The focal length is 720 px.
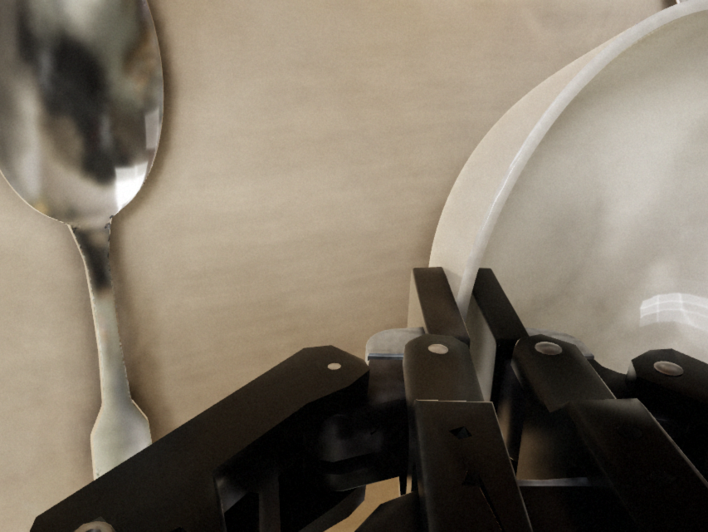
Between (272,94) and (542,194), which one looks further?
(542,194)

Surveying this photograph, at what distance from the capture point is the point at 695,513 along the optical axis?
0.08 meters

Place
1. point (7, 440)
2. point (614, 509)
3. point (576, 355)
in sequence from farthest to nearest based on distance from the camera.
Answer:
point (7, 440)
point (576, 355)
point (614, 509)

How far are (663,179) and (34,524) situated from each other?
0.684 feet

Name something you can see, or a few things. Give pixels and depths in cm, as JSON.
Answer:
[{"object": "spoon", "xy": [44, 94], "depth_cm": 16.2}]

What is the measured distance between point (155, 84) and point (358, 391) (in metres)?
0.10

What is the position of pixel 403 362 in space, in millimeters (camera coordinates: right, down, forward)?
(9, 17, 124)

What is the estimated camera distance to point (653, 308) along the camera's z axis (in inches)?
9.51

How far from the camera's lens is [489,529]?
7.8cm

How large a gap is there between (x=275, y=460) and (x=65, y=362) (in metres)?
0.11

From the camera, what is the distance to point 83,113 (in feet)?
0.55

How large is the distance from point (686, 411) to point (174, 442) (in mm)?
79

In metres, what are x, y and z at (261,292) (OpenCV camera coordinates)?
(-0.028, 0.008, 0.213)

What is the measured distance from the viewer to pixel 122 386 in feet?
0.62

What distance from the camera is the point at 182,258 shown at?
19.6cm

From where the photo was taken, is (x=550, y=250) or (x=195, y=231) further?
(x=550, y=250)

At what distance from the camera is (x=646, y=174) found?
0.753 feet

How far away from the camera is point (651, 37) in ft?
0.54
